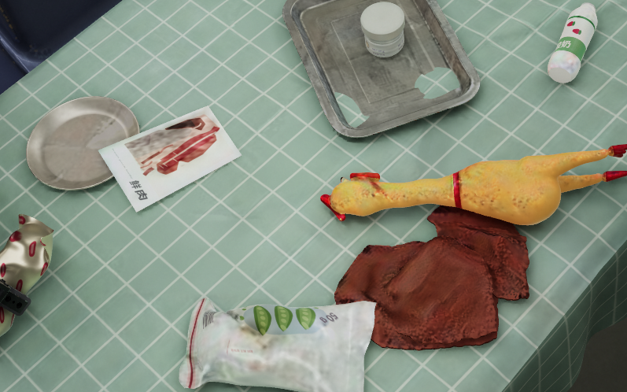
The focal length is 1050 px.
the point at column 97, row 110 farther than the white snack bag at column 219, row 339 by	23.8 cm
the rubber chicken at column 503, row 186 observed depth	109.2 cm
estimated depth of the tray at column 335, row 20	133.6 cm
